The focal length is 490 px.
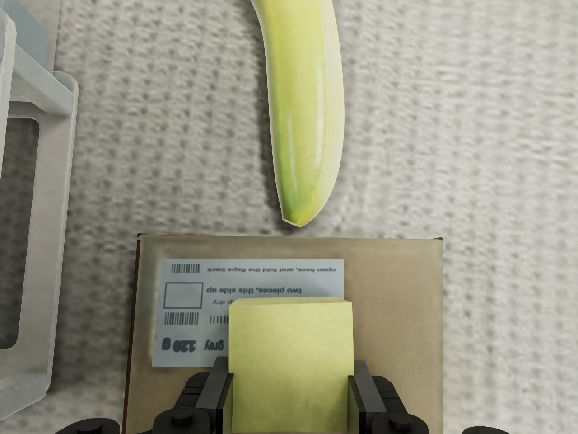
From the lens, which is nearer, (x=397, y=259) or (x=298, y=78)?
(x=397, y=259)

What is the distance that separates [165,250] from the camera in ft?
0.597

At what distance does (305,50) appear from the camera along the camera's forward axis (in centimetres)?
21.7

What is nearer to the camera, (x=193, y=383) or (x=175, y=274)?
(x=193, y=383)

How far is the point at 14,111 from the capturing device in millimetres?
241

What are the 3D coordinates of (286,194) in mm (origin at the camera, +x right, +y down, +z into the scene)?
(-1, -10, 222)

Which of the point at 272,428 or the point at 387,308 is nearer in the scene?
the point at 272,428

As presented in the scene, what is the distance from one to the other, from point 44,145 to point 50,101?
0.091 ft

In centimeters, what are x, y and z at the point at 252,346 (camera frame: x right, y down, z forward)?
(-1.0, 3.6, 13.7)

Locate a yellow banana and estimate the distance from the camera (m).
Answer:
(307, 175), 0.218 m

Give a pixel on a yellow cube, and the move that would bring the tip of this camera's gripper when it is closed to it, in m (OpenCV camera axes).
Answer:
[290, 380], offset (0.000, -0.008, -0.011)

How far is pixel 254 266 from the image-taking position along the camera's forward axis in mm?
182

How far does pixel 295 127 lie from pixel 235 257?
68mm

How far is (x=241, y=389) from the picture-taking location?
13.6 centimetres

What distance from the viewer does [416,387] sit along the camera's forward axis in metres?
0.178

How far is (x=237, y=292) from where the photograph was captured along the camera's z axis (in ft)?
0.591

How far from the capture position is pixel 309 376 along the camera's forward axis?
13.6 cm

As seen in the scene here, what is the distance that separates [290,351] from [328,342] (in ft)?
0.036

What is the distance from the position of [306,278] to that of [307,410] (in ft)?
0.182
